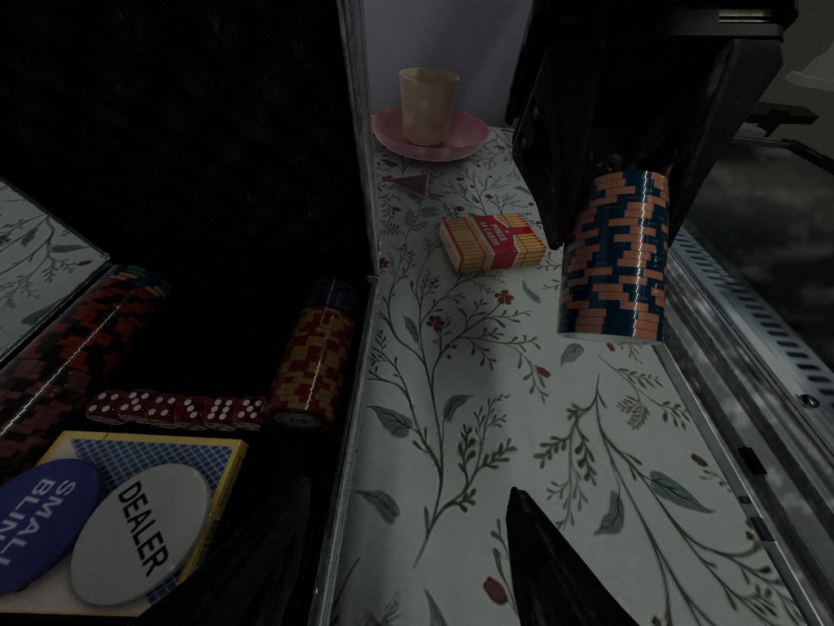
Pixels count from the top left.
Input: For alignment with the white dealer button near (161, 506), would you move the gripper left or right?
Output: Left
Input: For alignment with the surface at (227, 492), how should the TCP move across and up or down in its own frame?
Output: Left by 93 mm; down by 47 mm
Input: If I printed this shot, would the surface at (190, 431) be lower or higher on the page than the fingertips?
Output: Higher
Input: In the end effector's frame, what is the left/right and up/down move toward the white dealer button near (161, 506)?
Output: Left by 111 mm; down by 38 mm
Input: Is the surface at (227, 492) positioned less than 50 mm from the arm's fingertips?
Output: No
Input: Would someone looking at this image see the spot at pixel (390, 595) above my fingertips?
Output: No
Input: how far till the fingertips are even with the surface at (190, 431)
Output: 56 mm
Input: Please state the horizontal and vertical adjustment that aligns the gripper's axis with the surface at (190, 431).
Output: Left by 125 mm; down by 31 mm
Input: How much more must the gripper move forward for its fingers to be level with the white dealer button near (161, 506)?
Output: 20 mm
